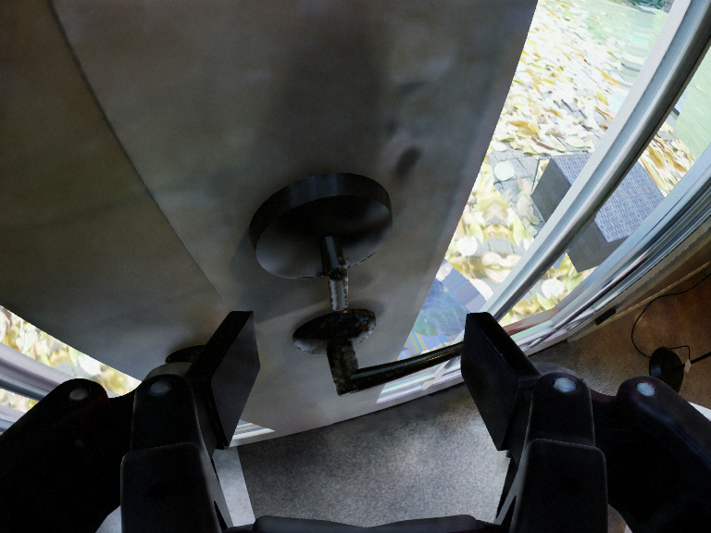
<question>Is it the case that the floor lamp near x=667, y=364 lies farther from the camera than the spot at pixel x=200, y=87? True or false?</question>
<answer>True</answer>
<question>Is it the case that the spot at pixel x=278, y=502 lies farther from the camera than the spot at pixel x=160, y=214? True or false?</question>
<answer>True</answer>
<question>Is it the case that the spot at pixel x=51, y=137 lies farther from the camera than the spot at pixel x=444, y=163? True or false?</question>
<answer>False</answer>
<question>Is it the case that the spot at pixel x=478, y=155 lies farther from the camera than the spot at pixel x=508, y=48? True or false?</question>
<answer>True</answer>
